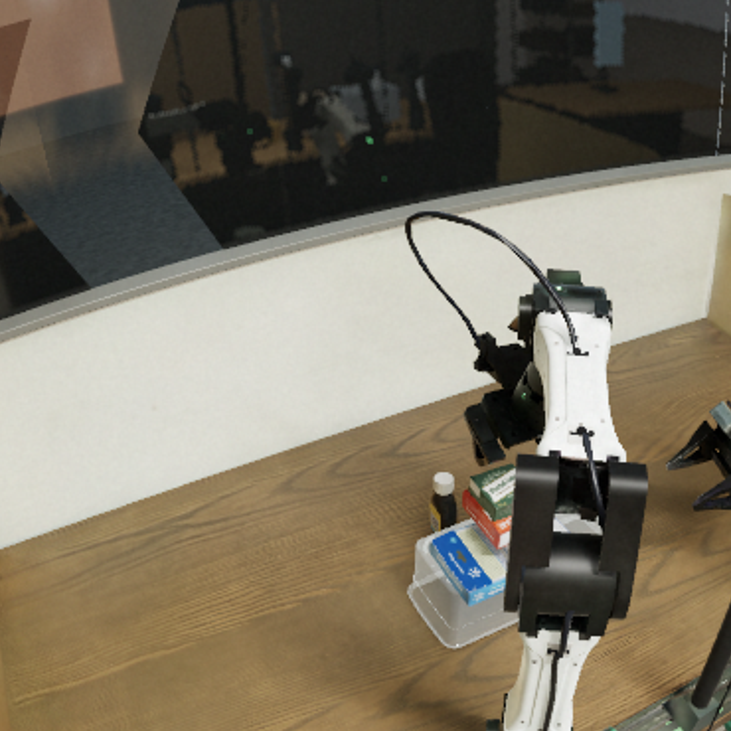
[request] Depth to the spot at pixel column 660, row 81, please.
[reply] About 1.35 meters
[request] Depth to the spot at pixel column 684, row 528, please.
[reply] About 1.09 meters
[request] Depth to the spot at pixel column 670, row 273, please.
[reply] About 1.56 meters
